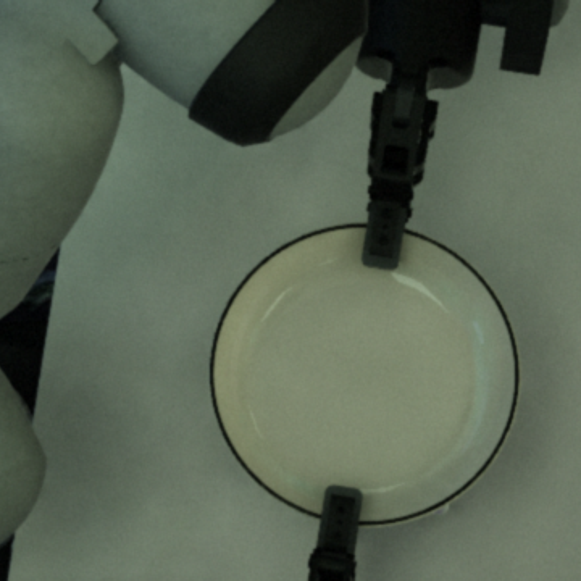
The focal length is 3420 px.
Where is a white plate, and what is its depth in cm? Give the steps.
Location: (309, 347)
Edges: (208, 356), (519, 394)
Apparent size = √((519 − 208)² + (394 − 356)²) = 313 px
Physical size ≈ 18.4 cm
Depth = focal length × physical size ÷ apparent size = 3420 × 18.4 ÷ 313 = 201.0 cm
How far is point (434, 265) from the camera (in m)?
2.041
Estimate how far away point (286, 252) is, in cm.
203.7
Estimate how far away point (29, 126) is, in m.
1.625
